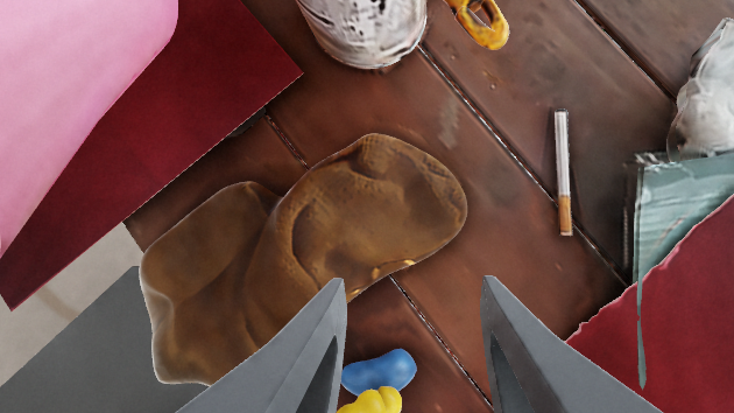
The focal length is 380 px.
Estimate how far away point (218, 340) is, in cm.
20.8
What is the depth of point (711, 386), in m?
0.210
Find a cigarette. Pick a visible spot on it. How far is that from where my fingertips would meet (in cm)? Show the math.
Where the fingertips would meet: at (413, 298), depth ≈ 10.9 cm
Cigarette: at (559, 128), depth ≈ 24.4 cm
Forward = object depth − fingertip depth = 24.4 − 10.9 = 13.5 cm
Right of the fingertips ≈ 9.0 cm
Down from the fingertips ≈ -6.5 cm
Total distance = √(forward² + right² + down²) = √(13.5² + 9.0² + (-6.5)²) = 17.5 cm
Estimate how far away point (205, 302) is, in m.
0.213
